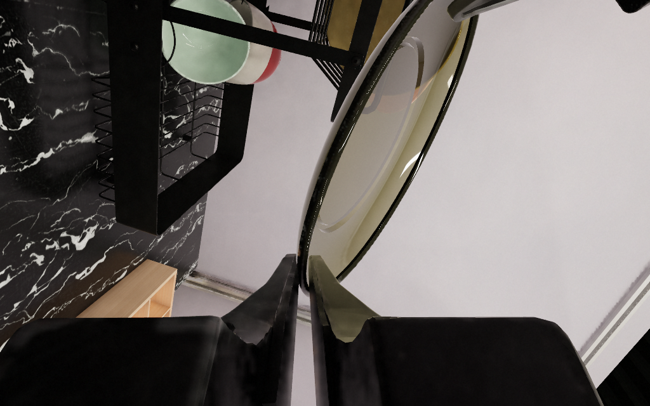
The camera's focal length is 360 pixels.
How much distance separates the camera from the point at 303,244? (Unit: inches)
Approximately 4.6 in.
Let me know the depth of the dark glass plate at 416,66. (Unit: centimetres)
Approximately 17.8 cm.
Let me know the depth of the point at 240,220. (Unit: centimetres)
Approximately 83.8 cm.
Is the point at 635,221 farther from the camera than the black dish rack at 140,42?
Yes.
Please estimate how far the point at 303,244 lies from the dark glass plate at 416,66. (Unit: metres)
Approximately 0.114 m.
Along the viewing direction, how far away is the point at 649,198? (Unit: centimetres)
Approximately 67.6 cm.
